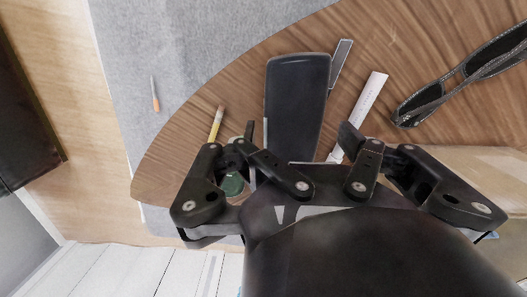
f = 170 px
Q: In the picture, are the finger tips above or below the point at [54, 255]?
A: In the picture, the finger tips are above the point at [54, 255].
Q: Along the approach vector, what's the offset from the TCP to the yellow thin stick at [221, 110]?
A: 0.024 m ahead.
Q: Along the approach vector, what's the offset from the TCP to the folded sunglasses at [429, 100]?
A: 0.030 m ahead.
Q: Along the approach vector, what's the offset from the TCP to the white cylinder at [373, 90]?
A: 0.018 m ahead.
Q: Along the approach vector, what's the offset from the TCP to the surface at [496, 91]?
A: 0.034 m ahead.
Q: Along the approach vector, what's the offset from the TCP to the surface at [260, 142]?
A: 0.032 m ahead.
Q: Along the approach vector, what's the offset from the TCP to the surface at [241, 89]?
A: 0.031 m ahead.
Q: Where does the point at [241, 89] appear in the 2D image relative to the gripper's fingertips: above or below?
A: The point at [241, 89] appears above the gripper's fingertips in the 2D image.
